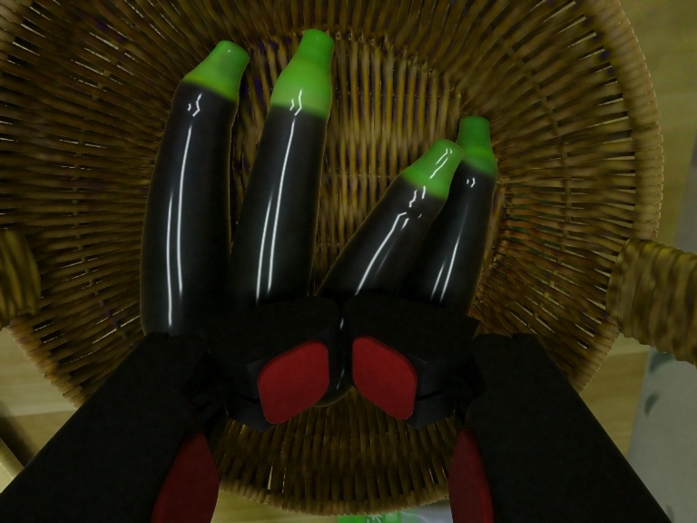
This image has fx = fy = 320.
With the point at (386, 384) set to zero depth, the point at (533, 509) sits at -6cm.
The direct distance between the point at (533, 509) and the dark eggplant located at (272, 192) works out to 14cm.
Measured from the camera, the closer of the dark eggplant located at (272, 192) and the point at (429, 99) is the dark eggplant located at (272, 192).
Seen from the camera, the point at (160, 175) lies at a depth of 15cm.
